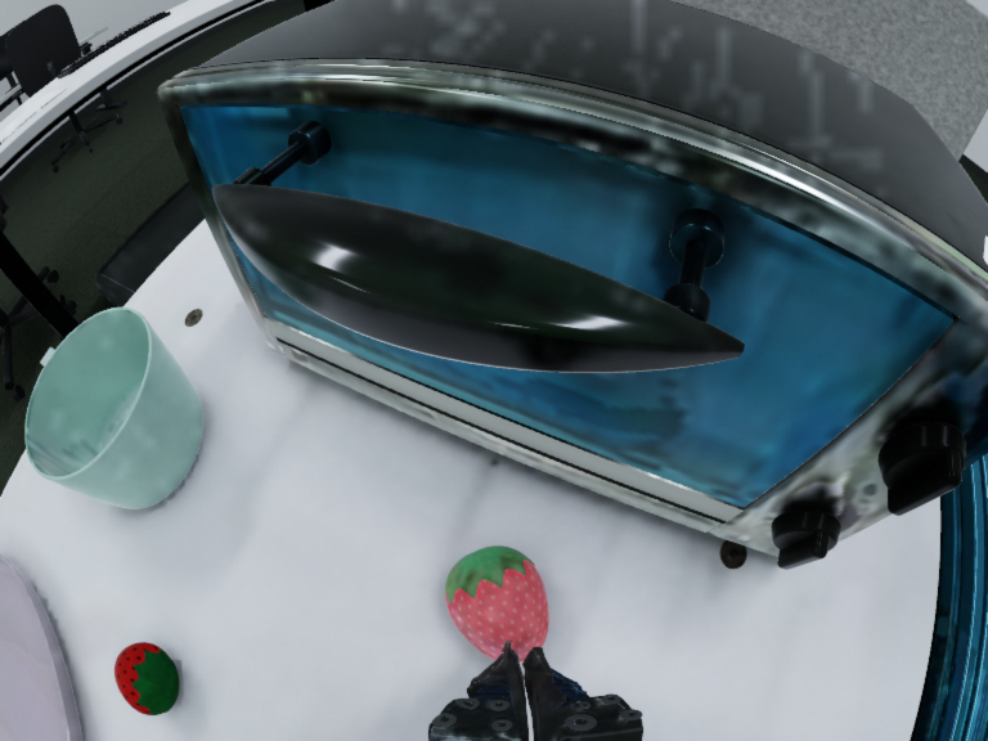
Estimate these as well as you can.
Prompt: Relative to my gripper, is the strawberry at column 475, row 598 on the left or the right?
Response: left

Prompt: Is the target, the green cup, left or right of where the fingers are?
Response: left

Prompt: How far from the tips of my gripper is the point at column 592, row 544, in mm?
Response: 93 mm

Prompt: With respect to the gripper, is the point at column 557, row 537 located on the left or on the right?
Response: right

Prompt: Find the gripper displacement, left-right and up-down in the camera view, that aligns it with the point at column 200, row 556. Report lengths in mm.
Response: 197 mm left; 11 mm up

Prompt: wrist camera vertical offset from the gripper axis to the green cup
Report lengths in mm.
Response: 83 mm up

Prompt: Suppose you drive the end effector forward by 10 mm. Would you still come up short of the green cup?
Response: yes

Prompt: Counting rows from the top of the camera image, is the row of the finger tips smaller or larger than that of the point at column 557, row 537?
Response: larger

